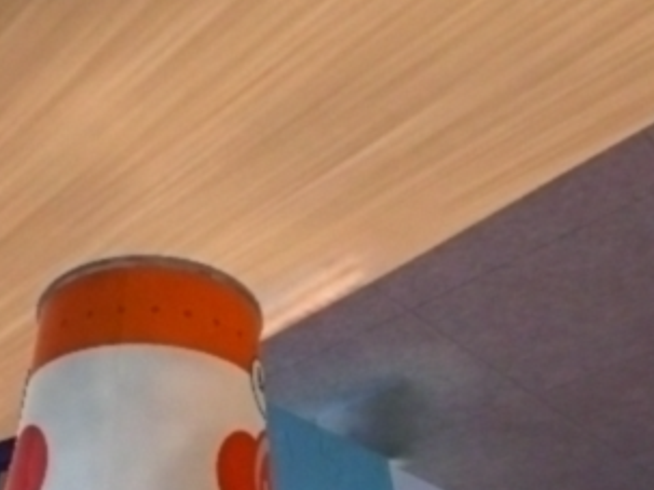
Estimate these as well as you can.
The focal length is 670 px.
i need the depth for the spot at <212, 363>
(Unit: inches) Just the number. 4.5
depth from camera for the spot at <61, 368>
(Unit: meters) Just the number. 0.110
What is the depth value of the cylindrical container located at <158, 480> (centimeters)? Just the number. 9.9
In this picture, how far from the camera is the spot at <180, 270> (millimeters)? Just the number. 121
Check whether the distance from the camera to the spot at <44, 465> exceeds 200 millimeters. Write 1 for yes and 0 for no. 0
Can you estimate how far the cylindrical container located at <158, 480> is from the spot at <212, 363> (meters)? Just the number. 0.021
